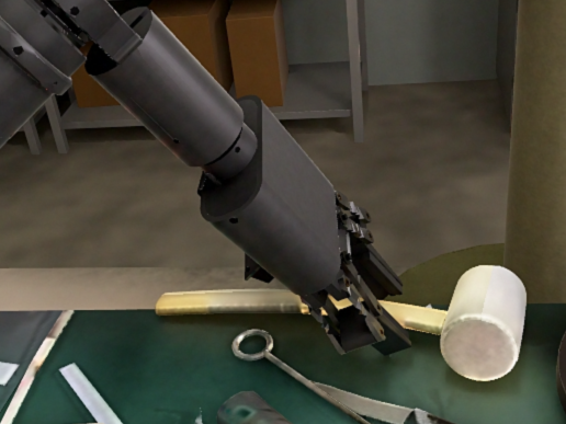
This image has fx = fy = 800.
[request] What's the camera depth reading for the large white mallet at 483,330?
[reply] Looks like 21.5 inches.
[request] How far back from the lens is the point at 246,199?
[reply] It's roughly 17.5 inches from the lens.
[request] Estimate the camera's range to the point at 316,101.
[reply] Roughly 100.7 inches.
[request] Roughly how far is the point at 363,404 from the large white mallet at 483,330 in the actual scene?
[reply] Around 3.9 inches, point to point.
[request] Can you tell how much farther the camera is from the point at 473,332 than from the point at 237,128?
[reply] The point at 473,332 is farther by 4.0 inches.
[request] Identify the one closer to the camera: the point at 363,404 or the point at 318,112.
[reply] Should be the point at 363,404.
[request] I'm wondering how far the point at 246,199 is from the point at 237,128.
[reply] My estimate is 1.6 inches.
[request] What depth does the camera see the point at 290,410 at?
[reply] Around 22.7 inches.
